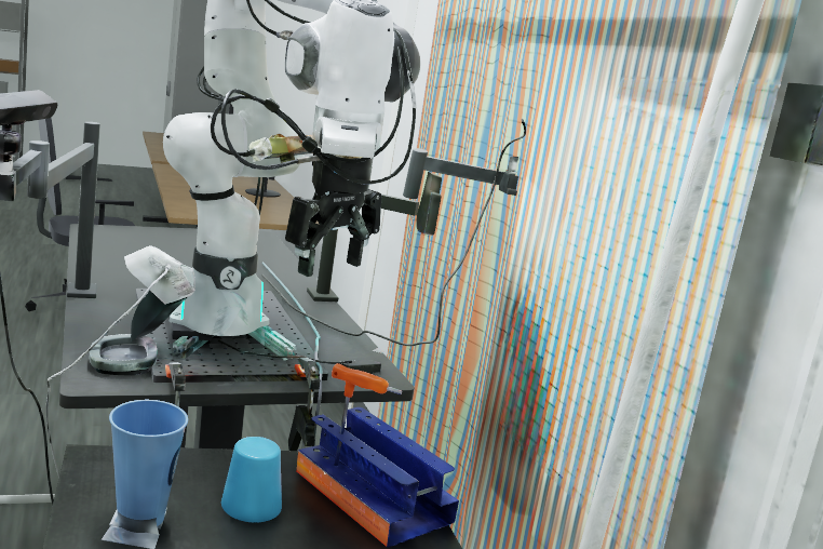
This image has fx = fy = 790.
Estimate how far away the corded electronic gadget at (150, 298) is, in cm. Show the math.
True size ≈ 21.4 cm
Edge pixels: (122, 374), (167, 254)
Size in the image = √((167 − 122)² + (374 − 254)²) = 128 px
Depth = focal length × true size / size in the image = 790 × 21.4 / 128 = 132.1 cm
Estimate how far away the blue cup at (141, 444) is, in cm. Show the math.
True size ≈ 13.6 cm
Edge pixels: (124, 516), (153, 399)
Size in the image = √((153 − 124)² + (516 − 399)²) = 121 px
Depth = focal length × true size / size in the image = 790 × 13.6 / 121 = 88.8 cm
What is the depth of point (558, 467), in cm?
183.2
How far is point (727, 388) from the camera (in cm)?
148.5
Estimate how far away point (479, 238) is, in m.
2.293
